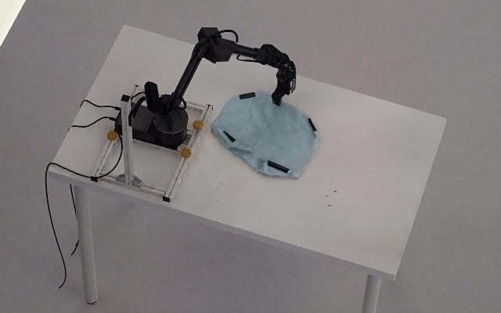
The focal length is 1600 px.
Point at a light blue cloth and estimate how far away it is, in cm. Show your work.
Pixel: (246, 132)
Edges: (225, 104), (309, 162)
Size in pixels = sqrt((309 - 225)**2 + (162 - 104)**2) = 102 px
Actual size ~ 30.5 cm
Depth = focal length * actual size / size in pixels = 1600 * 30.5 / 102 = 478.4 cm
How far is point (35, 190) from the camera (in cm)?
525.5
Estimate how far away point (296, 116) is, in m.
4.53
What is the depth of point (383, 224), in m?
4.33
